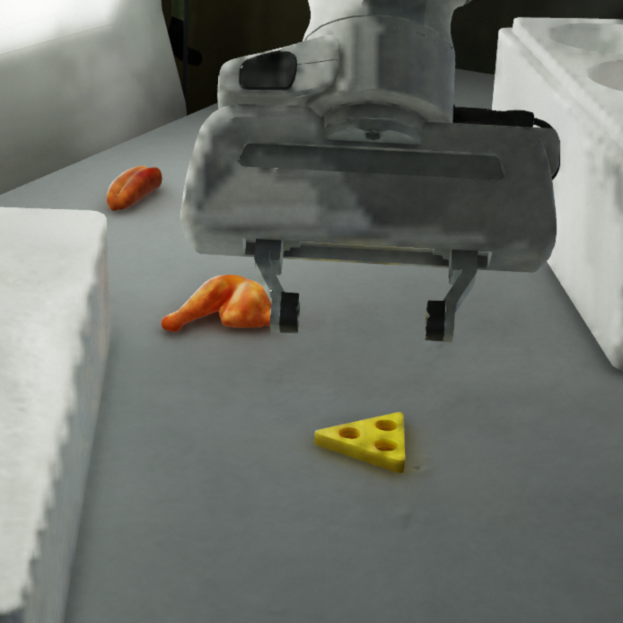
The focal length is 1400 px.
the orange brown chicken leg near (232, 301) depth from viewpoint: 88 centimeters
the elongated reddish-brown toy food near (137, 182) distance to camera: 107 centimeters
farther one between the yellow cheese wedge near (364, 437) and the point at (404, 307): the point at (404, 307)
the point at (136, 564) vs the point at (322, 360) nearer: the point at (136, 564)
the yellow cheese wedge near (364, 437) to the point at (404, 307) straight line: 19 centimeters
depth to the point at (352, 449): 73 centimeters
